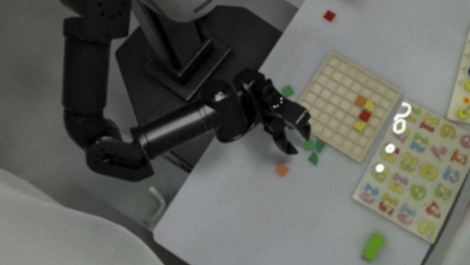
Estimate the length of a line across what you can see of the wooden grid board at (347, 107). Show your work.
Physical size ~ 22.4 cm
Edges: (308, 84), (381, 127)
Apparent size = sqrt((381 - 308)**2 + (127 - 84)**2) = 85 px
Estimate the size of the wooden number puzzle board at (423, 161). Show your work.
Physical size ~ 30.3 cm
Edges: (392, 221), (445, 119)
Apparent size = sqrt((445 - 392)**2 + (221 - 119)**2) = 115 px
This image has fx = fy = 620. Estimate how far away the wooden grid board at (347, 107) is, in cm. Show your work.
Depth = focal length * physical size / apparent size = 620 * 22.4 / 85 = 163.4 cm
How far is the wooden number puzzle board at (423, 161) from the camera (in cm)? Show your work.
Depth = focal length * physical size / apparent size = 620 * 30.3 / 115 = 163.4 cm
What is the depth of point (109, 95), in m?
2.46
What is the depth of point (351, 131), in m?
1.63
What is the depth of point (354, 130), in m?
1.63
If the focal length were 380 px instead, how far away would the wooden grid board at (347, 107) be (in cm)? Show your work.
Depth = focal length * physical size / apparent size = 380 * 22.4 / 85 = 100.1 cm
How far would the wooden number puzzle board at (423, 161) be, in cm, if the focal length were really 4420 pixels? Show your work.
Depth = focal length * physical size / apparent size = 4420 * 30.3 / 115 = 1164.6 cm
